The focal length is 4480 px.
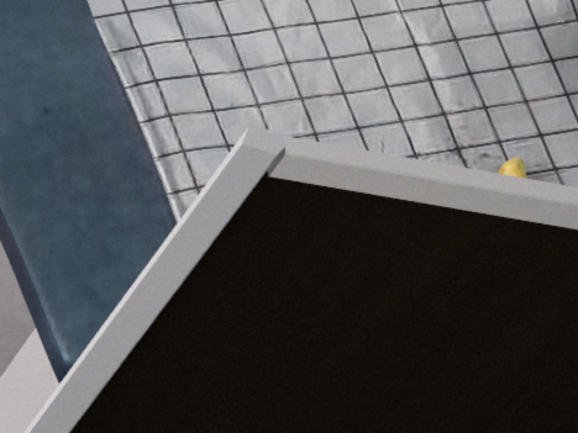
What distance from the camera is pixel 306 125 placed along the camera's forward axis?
4.174 metres

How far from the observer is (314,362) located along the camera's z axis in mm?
3061

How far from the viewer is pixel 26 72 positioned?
13.403 feet

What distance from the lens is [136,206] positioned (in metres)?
4.058

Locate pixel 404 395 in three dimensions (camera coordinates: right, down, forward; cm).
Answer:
(8.0, 12.4, 310.8)

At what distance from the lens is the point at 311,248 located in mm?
2927

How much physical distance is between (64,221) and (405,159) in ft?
3.952

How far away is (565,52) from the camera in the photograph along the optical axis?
170.77 inches

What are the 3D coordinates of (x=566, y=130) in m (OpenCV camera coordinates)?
(0.266, -0.083, 4.291)

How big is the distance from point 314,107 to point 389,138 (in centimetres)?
7.9

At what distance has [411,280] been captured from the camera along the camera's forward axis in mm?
2968

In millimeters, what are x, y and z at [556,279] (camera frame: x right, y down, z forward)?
(177, 42, 2975)

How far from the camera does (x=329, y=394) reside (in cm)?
309.9

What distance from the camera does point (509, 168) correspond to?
4208 millimetres
